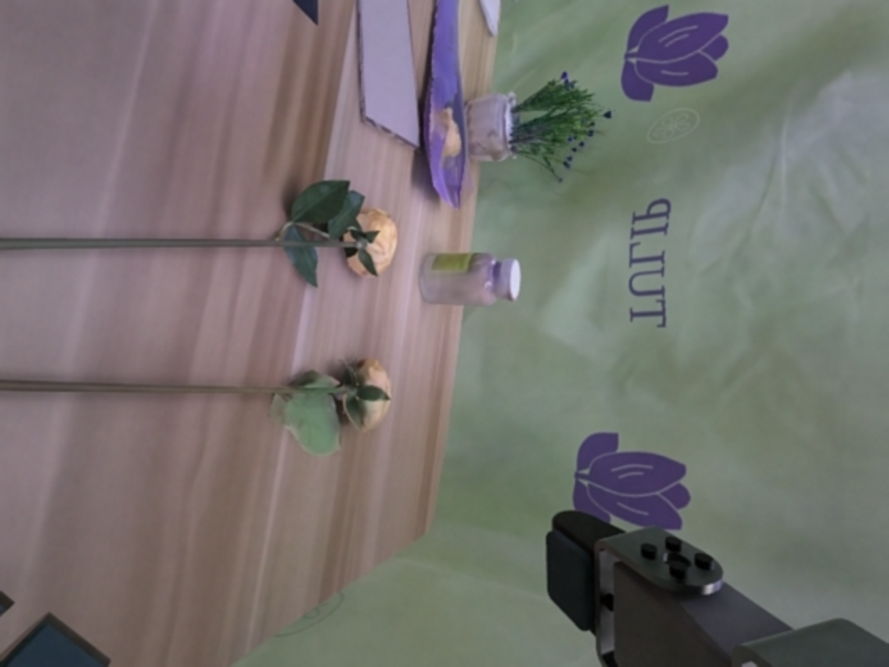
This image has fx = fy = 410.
nearer item, the translucent jar @ (434, 282) vs the flower pot: The translucent jar
Distance (the purple bouquet sleeve @ (447, 78), the flower pot @ (491, 131)): 4.7 inches
longest extent of the translucent jar @ (434, 282): 3.9 inches
depth reading for the purple bouquet sleeve @ (447, 78): 19.4 inches
measured distance the yellow rose @ (361, 234) to the translucent jar @ (434, 282): 6.0 inches
width across the translucent jar @ (434, 282): 2.5 inches
